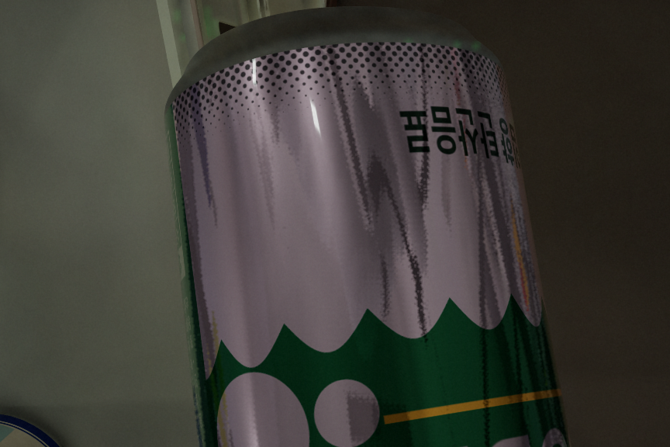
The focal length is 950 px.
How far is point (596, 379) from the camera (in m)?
0.56
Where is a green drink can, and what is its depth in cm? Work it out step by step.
Pixel: (373, 133)
Edge pixels: (177, 255), (530, 218)
Size in the image = sqrt((530 - 177)^2 + (255 - 218)^2) = 355 px
True size: about 4.9 cm
Depth = focal length * true size / size in the image = 950 * 4.9 / 355 = 13.1 cm
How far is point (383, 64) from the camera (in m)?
0.12
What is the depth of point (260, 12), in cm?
37.5
